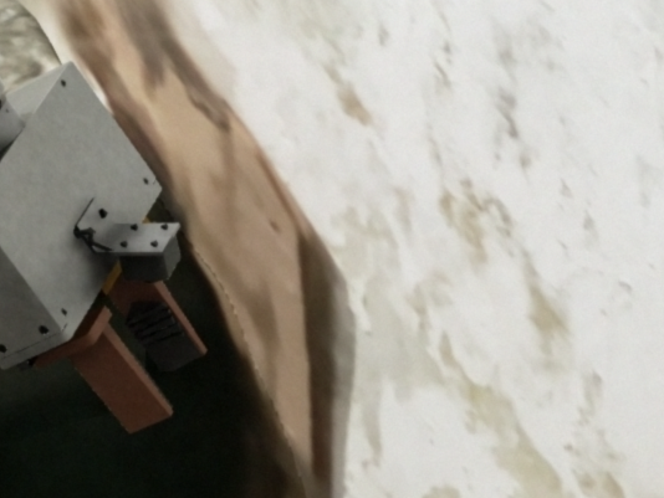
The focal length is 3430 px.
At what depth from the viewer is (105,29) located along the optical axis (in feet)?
7.441

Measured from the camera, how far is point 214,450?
2.370m

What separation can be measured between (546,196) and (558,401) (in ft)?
0.434

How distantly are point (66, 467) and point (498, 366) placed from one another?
0.829 meters

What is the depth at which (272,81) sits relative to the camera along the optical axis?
6.728 ft

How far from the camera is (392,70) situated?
1900 millimetres

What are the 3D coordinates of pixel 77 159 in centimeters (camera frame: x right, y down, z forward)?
(-12.5, -4.4, 168.7)

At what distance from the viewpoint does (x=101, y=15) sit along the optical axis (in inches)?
89.19

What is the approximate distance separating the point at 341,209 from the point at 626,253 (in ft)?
1.078

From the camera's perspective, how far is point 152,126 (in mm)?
2253

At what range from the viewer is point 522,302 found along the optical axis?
1.860 meters

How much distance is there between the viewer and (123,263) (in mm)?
1669

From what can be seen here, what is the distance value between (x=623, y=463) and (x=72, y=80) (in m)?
0.363

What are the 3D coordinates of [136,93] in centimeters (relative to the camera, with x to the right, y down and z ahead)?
(-12.9, -10.3, 225.9)

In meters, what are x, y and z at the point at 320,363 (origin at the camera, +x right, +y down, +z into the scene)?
(-0.007, 0.071, 2.141)

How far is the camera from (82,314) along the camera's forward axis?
5.388ft
